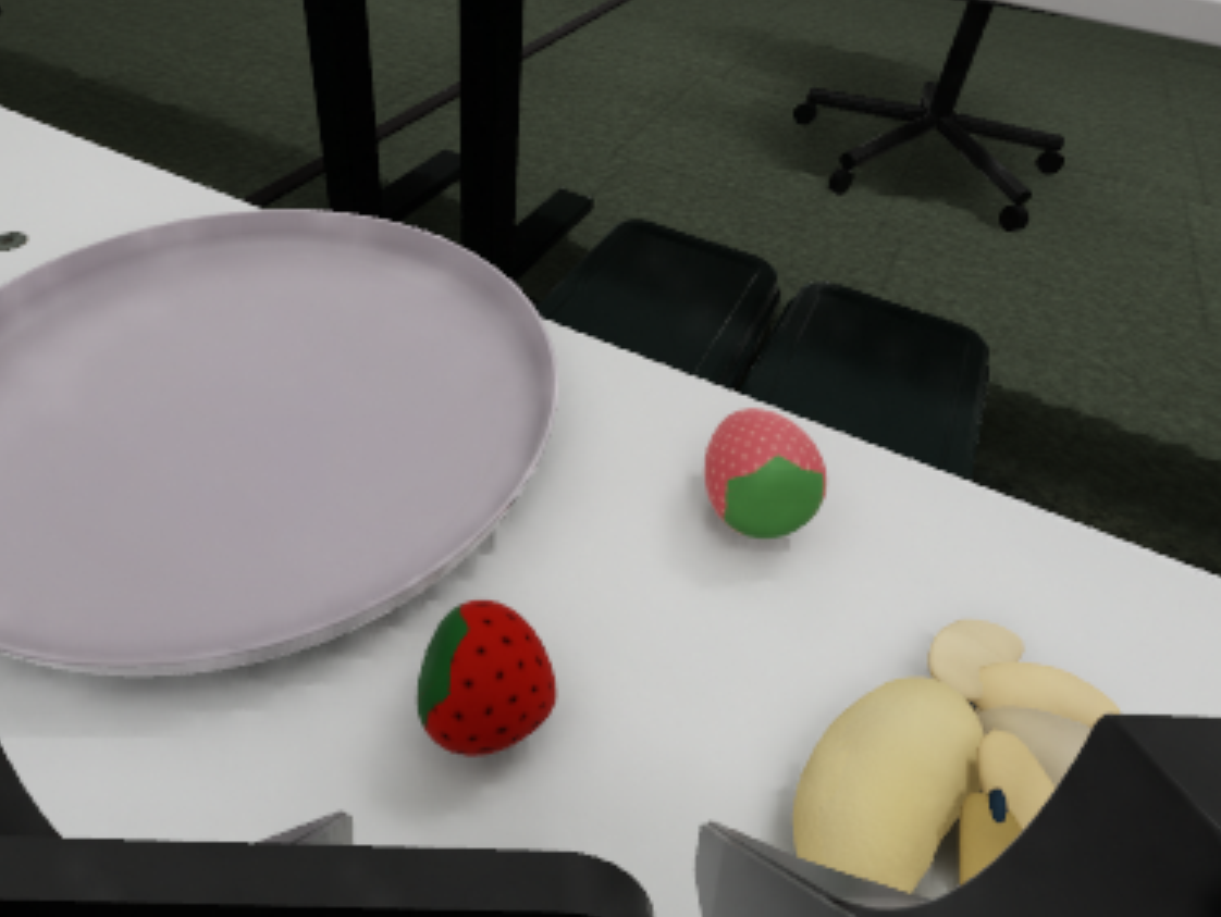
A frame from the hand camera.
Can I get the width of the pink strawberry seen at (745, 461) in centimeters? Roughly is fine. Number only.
4
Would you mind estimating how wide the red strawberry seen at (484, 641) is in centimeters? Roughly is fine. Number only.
4
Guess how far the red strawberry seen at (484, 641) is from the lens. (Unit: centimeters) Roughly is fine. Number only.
24
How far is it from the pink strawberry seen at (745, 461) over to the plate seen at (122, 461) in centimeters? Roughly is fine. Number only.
25
